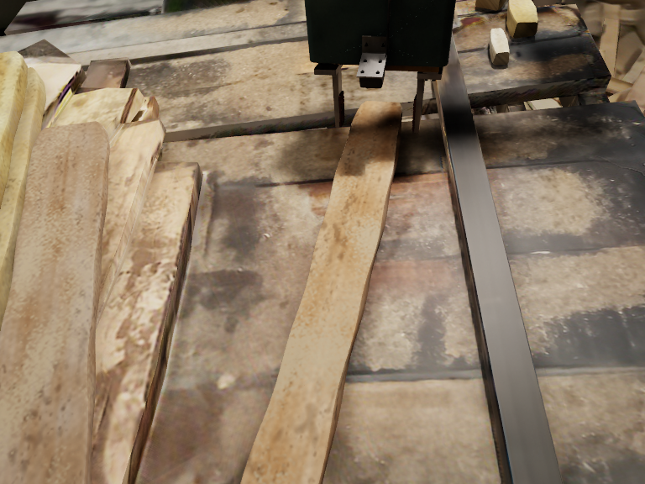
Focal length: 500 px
Question: How much is the distance from the long dark grey bar at (481, 234) to the light brown wood slat at (291, 432)?
Answer: 26.4 cm

Question: Between the light brown wood slat at (291, 432) and the small pale offcut at (497, 43), which is further from where the shot was taken?
Answer: the small pale offcut

Question: How far is point (431, 16) from me, looking through this camera?
Answer: 49.2 cm

